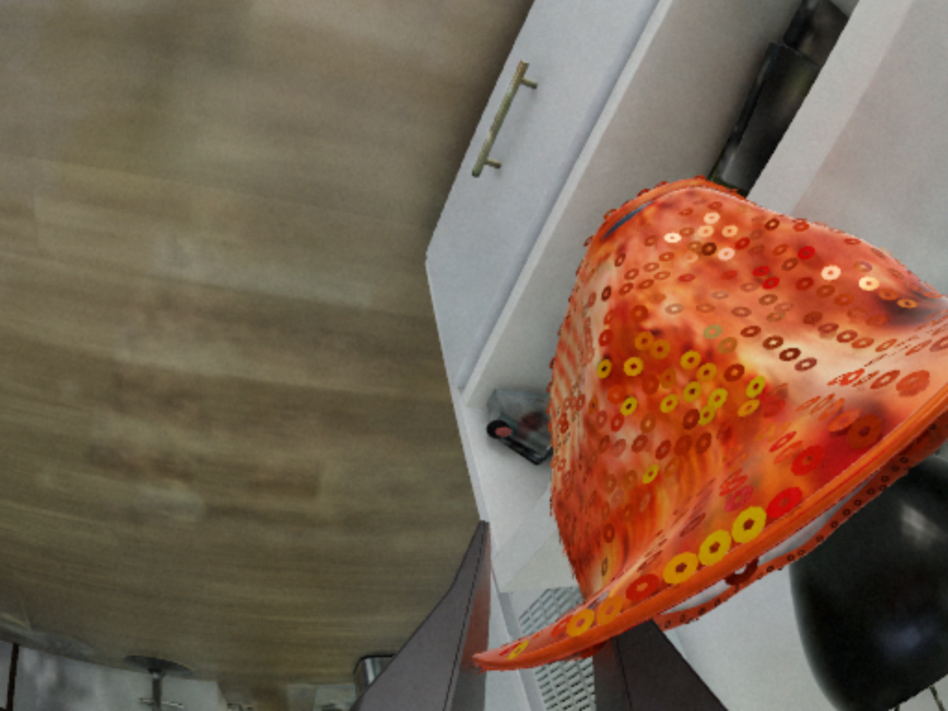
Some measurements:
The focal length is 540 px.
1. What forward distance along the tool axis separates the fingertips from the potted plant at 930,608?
around 0.071 m
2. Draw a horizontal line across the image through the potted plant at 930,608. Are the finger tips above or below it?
above
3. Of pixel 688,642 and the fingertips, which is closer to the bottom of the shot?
pixel 688,642
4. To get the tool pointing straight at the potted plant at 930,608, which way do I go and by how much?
right 0.269 m / down 0.176 m
